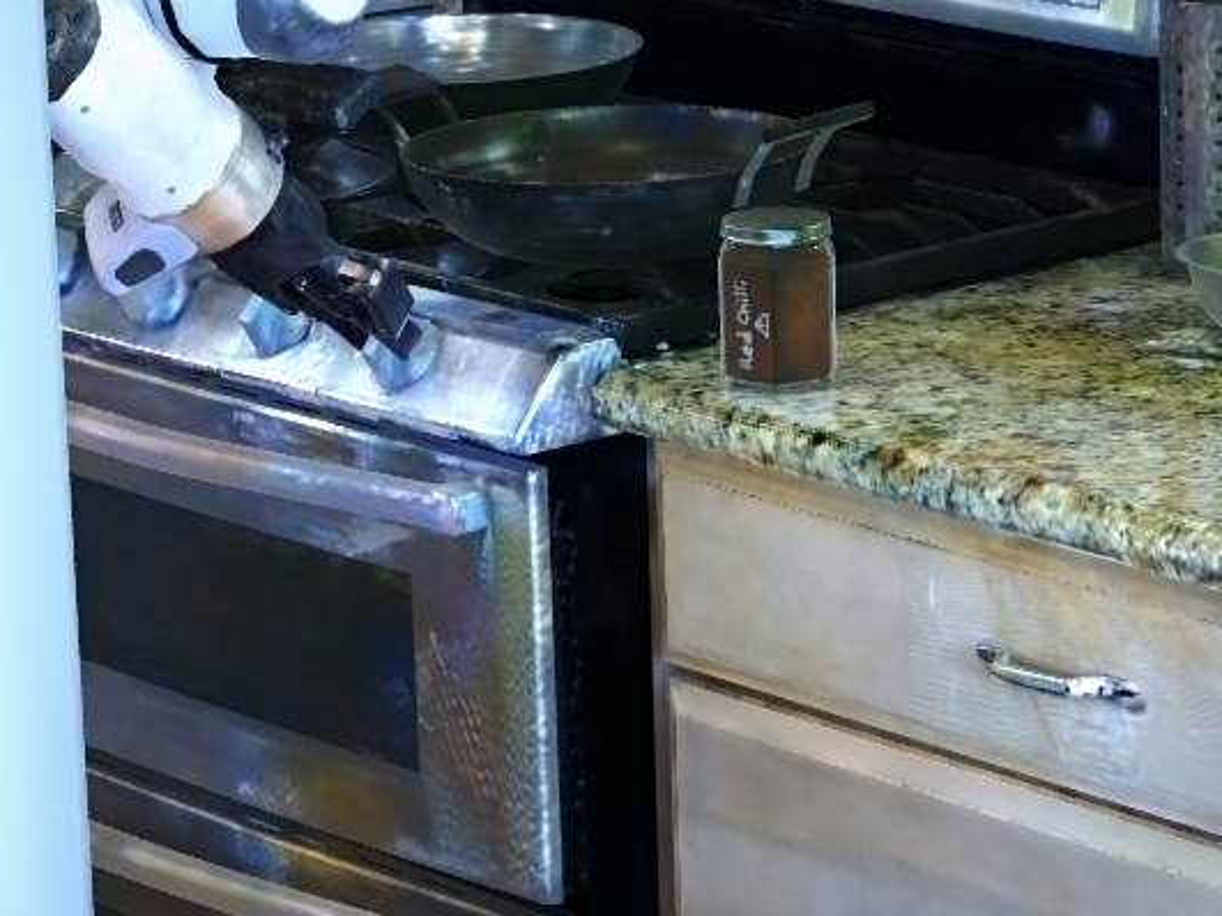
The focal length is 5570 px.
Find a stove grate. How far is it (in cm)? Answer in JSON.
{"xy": [914, 261], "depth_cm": 354.6}
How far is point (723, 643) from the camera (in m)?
3.354
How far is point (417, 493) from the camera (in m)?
3.404
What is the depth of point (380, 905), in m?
3.551
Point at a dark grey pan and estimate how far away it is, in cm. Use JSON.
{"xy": [670, 208], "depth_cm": 343.2}
